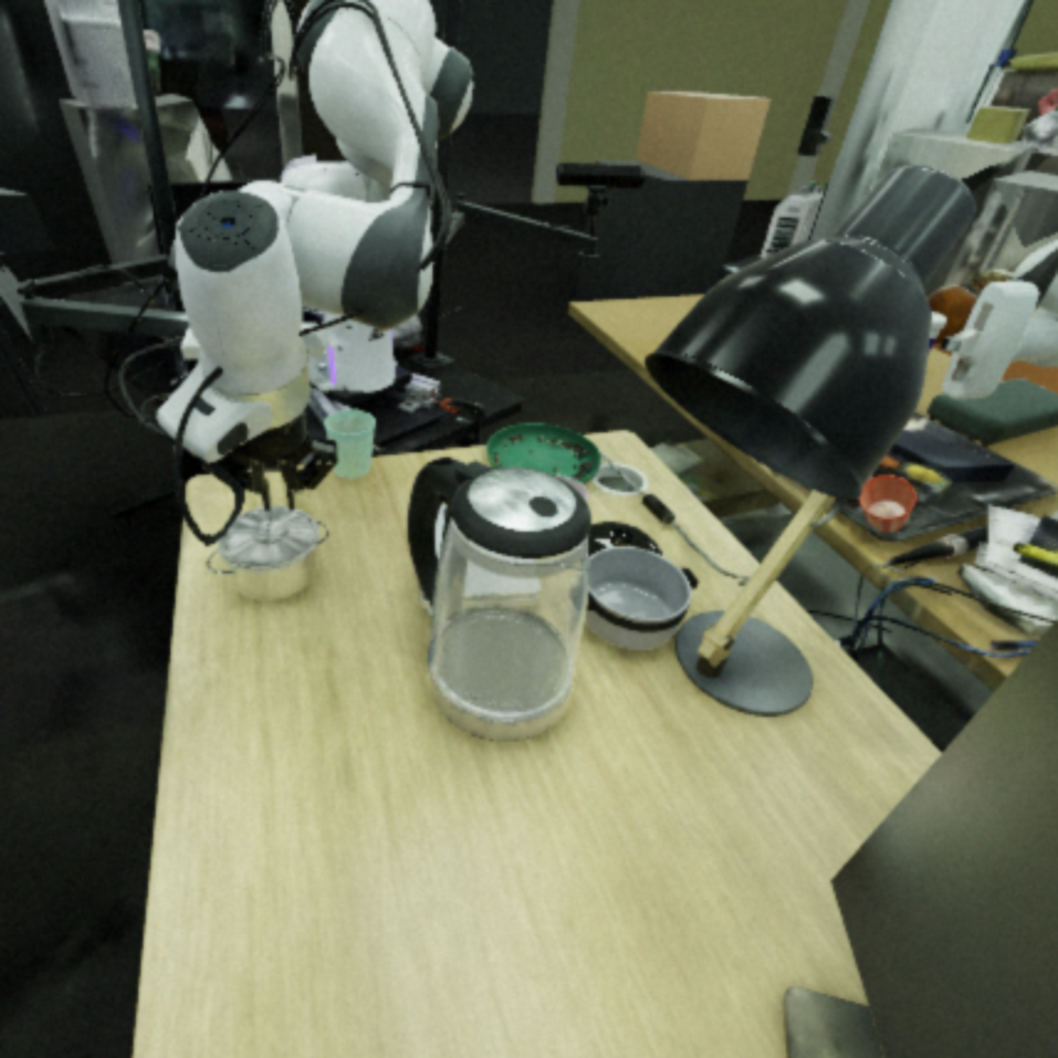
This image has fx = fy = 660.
the clear glass container at x=520, y=688 max extent:
27 cm.
nearest to cam (the desk lamp at x=812, y=327|the clear glass container at x=520, y=688):
The desk lamp.
breadth of the clear glass container at x=520, y=688:
15 cm.
the grey round container at x=656, y=601 depth value:
83 cm.
